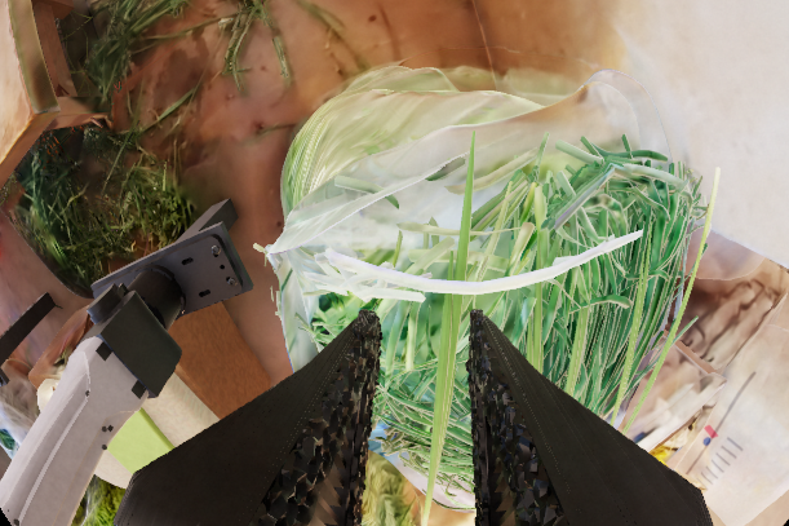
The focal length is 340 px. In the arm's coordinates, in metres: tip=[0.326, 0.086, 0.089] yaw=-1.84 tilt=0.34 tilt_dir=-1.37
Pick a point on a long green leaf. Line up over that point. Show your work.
Long green leaf: pixel (451, 301)
Where the gripper would land: (405, 291)
Gap right in the image ≈ 0.027 m
Gap up in the image ≈ -0.023 m
Image right, in the arm's axes = (cos(yaw), sin(yaw)) = (cos(-1.84), sin(-1.84)) = (-0.266, -0.964)
Image up, in the arm's axes = (-sin(yaw), cos(yaw)) = (0.964, -0.266)
Move = gap right × image right + gap up × image up = 0.027 × (-0.266, -0.964) + (-0.023) × (0.964, -0.266) = (-0.029, -0.020) m
Goal = tip + move = (0.326, 0.086) + (-0.029, -0.020) = (0.297, 0.066) m
Length of the move = √((-0.029)² + (-0.020)²) = 0.035 m
Lined up already (within 0.02 m)? 0.035 ≥ 0.02, so no
